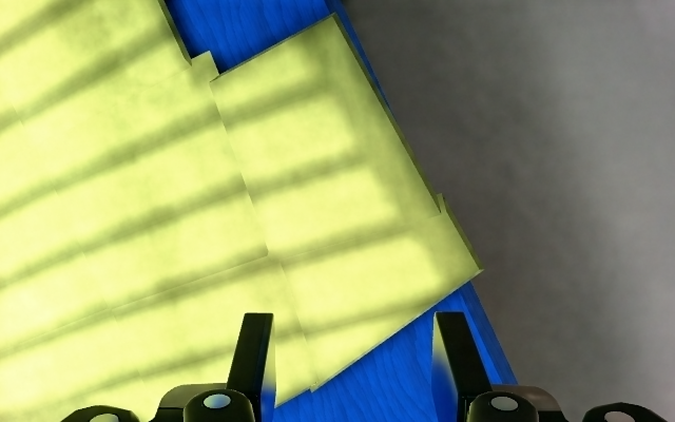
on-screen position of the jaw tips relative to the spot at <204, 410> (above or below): above
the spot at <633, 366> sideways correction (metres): 0.128 to the right
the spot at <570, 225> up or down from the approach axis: down
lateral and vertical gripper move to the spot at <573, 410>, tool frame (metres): 0.105 to the right; 0.105 down
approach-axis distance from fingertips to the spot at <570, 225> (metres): 0.154
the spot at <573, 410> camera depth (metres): 0.348
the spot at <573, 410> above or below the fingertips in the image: below
